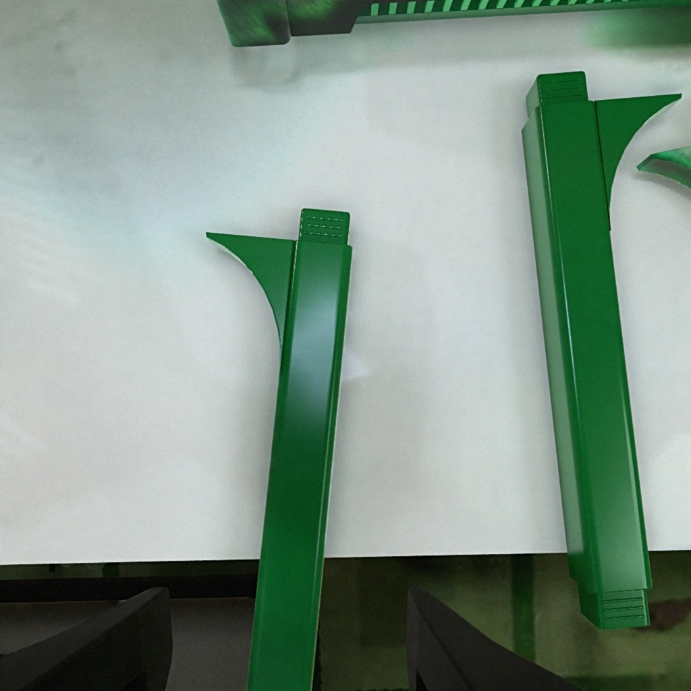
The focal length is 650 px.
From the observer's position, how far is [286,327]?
199mm

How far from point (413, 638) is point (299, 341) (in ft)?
0.353

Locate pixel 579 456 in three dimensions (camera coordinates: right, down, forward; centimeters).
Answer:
(7.0, 3.3, 19.5)

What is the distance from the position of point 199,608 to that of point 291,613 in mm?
599

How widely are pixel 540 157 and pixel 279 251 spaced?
0.287 ft

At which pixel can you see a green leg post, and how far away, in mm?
(300,277), 200 mm

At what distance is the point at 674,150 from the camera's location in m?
0.203

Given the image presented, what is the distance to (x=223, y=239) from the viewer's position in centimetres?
20.1

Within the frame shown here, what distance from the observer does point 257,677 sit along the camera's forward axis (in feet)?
0.623

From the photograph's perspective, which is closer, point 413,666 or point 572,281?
point 413,666

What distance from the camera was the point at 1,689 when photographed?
0.218 feet

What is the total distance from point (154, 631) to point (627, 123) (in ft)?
0.634

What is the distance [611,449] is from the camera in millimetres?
195

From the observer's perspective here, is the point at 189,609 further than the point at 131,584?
No

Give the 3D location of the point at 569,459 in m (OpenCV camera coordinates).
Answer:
(0.069, 0.035, 0.201)

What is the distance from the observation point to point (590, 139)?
203mm

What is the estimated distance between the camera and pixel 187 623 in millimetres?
713
